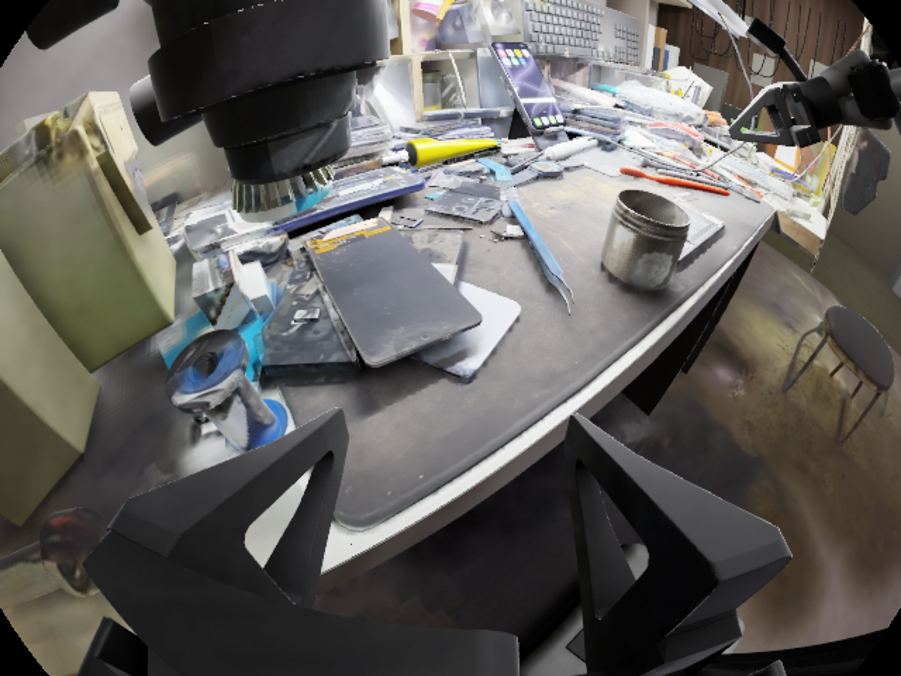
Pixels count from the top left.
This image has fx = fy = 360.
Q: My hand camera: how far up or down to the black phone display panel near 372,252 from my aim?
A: up: 16 mm
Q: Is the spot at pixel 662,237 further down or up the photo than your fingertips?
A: up
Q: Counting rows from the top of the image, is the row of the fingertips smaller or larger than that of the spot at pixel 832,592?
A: smaller
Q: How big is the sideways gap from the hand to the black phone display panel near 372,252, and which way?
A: left: 68 mm
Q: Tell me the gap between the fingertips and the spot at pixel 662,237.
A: 191 mm
